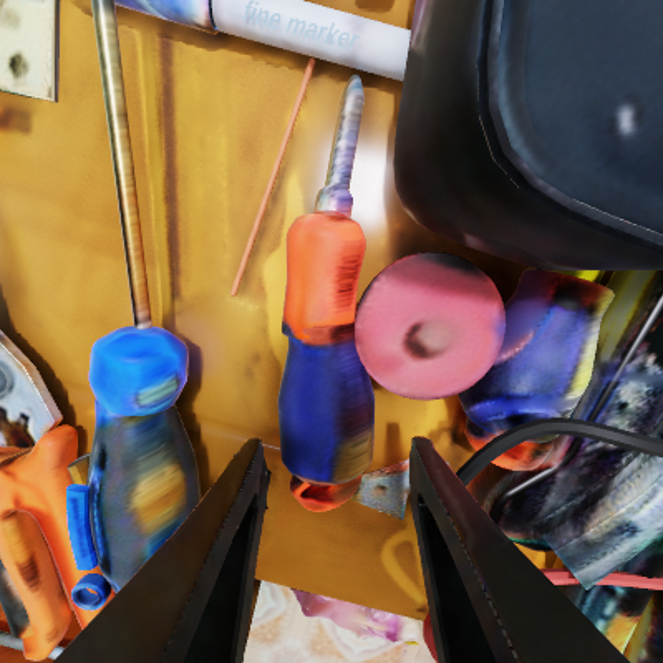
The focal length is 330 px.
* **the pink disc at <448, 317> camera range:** 4 inches
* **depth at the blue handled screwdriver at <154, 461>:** 4 inches
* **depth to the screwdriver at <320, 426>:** 4 inches
